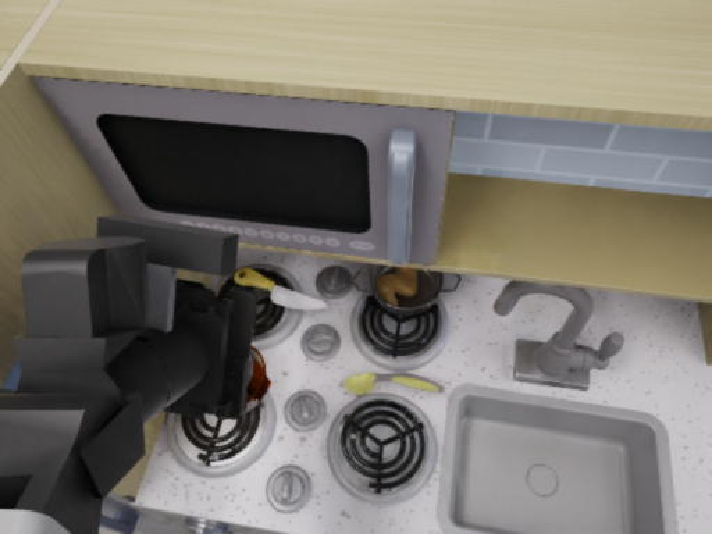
How distant is the tap spout at [565, 335] from the stove knob at [309, 415]?
[A] 56.2 cm
[B] 31.8 cm
-> B
Which has the larger distance to the camera, the tap spout at [565, 335] or the spot at [276, 155]?
[A] the tap spout at [565, 335]
[B] the spot at [276, 155]
-> A
Is the microwave door at [288, 196] nearer than 70 cm to the camera or not?
[A] Yes
[B] No
-> A
how far is it the spot at [691, 120] to the yellow handled knife at [296, 298]
[A] 230.1 cm
[B] 53.7 cm
[C] 111.2 cm
[D] 476.4 cm
-> B
Camera distance of the silver metal pot at [426, 278]?
[A] 80.4 cm
[B] 135.0 cm
-> A
So how far is the microwave door at [288, 196] from the silver metal pot at [426, 278]?
[A] 8.5 cm
[B] 33.8 cm
[C] 17.0 cm
-> B
Does the gap between the lens and the yellow handled knife at [296, 298] exceed 110 cm?
[A] No
[B] Yes
-> A
The stove knob at [309, 415] is how far from the camera?
[A] 39.6 cm
[B] 71.3 cm
-> B
